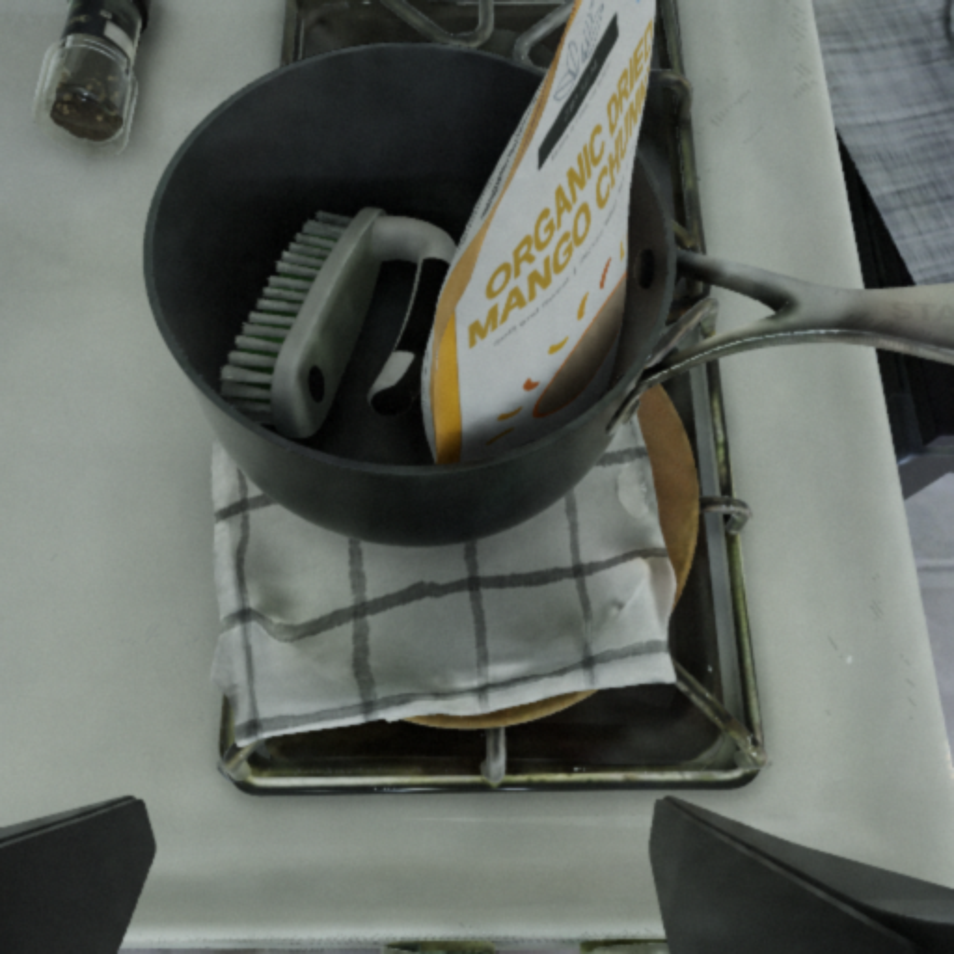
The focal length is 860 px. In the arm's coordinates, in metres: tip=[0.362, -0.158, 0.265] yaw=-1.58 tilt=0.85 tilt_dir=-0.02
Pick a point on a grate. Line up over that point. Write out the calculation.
Grate: pixel (749, 738)
Where the gripper would land: (445, 795)
Offset right in the image: about 0.114 m
Offset up in the image: about 0.020 m
Image right, in the arm's axes = (cos(yaw), sin(yaw)) = (cos(-1.58), sin(-1.58)) = (-0.009, -1.000)
Image up, in the arm's axes = (-sin(yaw), cos(yaw)) = (1.000, -0.009)
Move = offset right * image right + offset up * image up = 0.114 * (-0.009, -1.000) + 0.020 * (1.000, -0.009) = (0.019, -0.114) m
New position = tip + move = (0.362, -0.158) + (0.019, -0.114) = (0.381, -0.272) m
Distance to move = sqrt(0.019^2 + (-0.114)^2) = 0.116 m
Lined up already (within 0.02 m)? 0.116 >= 0.02, so no
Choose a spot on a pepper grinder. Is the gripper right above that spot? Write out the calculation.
Pepper grinder: pixel (69, 90)
Where the gripper would land: (445, 795)
Offset right in the image: about -0.179 m
Offset up in the image: about 0.314 m
Image right, in the arm's axes = (cos(yaw), sin(yaw)) = (cos(-1.58), sin(-1.58)) = (-0.009, -1.000)
Image up, in the arm's axes = (-sin(yaw), cos(yaw)) = (1.000, -0.009)
Move = offset right * image right + offset up * image up = -0.179 * (-0.009, -1.000) + 0.314 * (1.000, -0.009) = (0.316, 0.176) m
New position = tip + move = (0.362, -0.158) + (0.316, 0.176) = (0.678, 0.018) m
Distance to move = sqrt(0.316^2 + 0.176^2) = 0.362 m
Lined up (within 0.02 m)? 0.362 >= 0.02, so no
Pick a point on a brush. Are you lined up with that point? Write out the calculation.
Brush: pixel (323, 278)
Where the gripper would land: (445, 795)
Offset right in the image: about -0.044 m
Offset up in the image: about 0.179 m
Image right, in the arm's axes = (cos(yaw), sin(yaw)) = (cos(-1.58), sin(-1.58)) = (-0.009, -1.000)
Image up, in the arm's axes = (-sin(yaw), cos(yaw)) = (1.000, -0.009)
Move = offset right * image right + offset up * image up = -0.044 * (-0.009, -1.000) + 0.179 * (1.000, -0.009) = (0.179, 0.042) m
New position = tip + move = (0.362, -0.158) + (0.179, 0.042) = (0.541, -0.116) m
Distance to move = sqrt(0.179^2 + 0.042^2) = 0.184 m
Lined up (within 0.02 m)? 0.184 >= 0.02, so no
